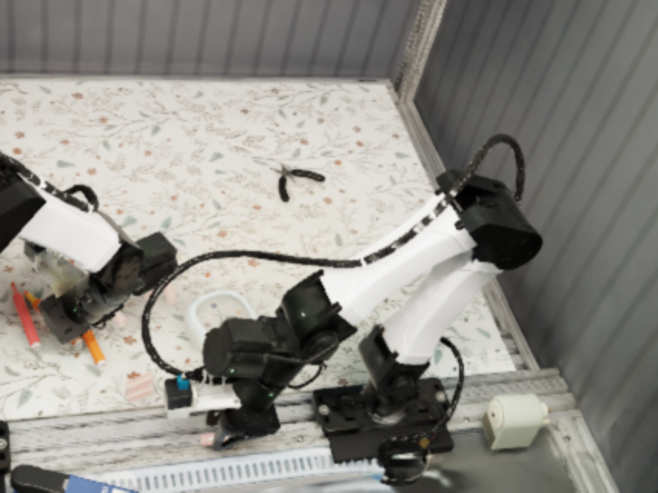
Distance of the pale green rounded block at x=520, y=425 from the lens? Round it. Don't use digits.

one hundred thirty-eight centimetres

Do you think the orange pen at x=88, y=339 or the black pliers at x=284, y=194 is closer to the camera?

the orange pen

What's the z-distance of the spot at x=584, y=341 from the camera? Round it. Don't use digits.

one hundred forty-six centimetres

